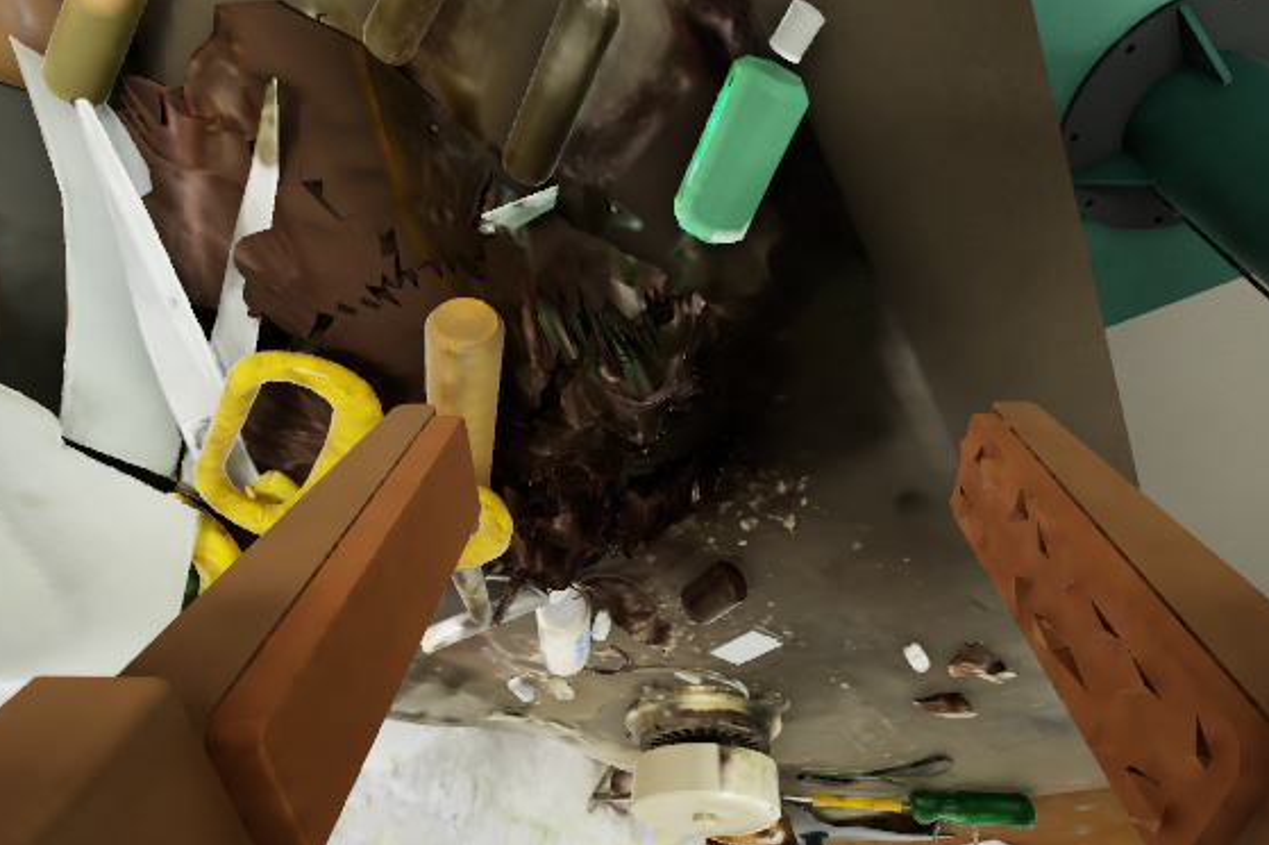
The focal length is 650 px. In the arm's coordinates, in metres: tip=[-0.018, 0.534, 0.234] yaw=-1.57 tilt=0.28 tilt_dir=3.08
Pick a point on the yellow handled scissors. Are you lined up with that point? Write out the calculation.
Yellow handled scissors: pixel (146, 266)
Spot straight below the gripper: (707, 46)
Error right in the picture: about -0.159 m
Error up in the picture: about -0.044 m
Picture right, in the arm's axes = (cos(yaw), sin(yaw)) = (cos(-1.57), sin(-1.57)) = (0.001, -1.000)
Picture up, in the arm's axes = (-sin(yaw), cos(yaw)) = (1.000, 0.001)
Move = error right * picture right + error up * picture up = -0.159 * (0.001, -1.000) + (-0.044) * (1.000, 0.001) = (-0.044, 0.159) m
Goal = tip + move = (-0.018, 0.534) + (-0.044, 0.159) = (-0.062, 0.693) m
Length of the move = sqrt((-0.044)^2 + 0.159^2) = 0.165 m
Lined up (within 0.02 m)? 0.165 >= 0.02, so no
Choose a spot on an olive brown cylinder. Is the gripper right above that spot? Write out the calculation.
Olive brown cylinder: pixel (409, 3)
Spot straight below the gripper: (707, 46)
Error right in the picture: about -0.076 m
Error up in the picture: about 0.015 m
Picture right, in the arm's axes = (cos(yaw), sin(yaw)) = (cos(-1.57), sin(-1.57)) = (0.001, -1.000)
Picture up, in the arm's axes = (-sin(yaw), cos(yaw)) = (1.000, 0.001)
Move = error right * picture right + error up * picture up = -0.076 * (0.001, -1.000) + 0.015 * (1.000, 0.001) = (0.015, 0.076) m
Goal = tip + move = (-0.018, 0.534) + (0.015, 0.076) = (-0.003, 0.610) m
Length of the move = sqrt(0.015^2 + 0.076^2) = 0.077 m
Lined up (within 0.02 m)? 0.077 >= 0.02, so no
